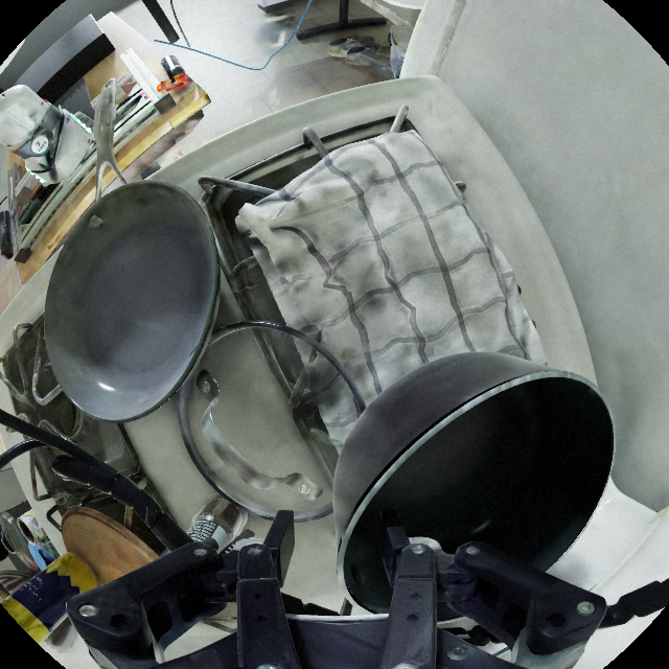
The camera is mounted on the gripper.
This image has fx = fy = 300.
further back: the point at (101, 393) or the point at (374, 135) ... point at (374, 135)
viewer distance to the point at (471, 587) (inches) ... 2.7
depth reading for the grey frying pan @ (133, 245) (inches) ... 9.2
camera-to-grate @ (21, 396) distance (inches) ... 7.7
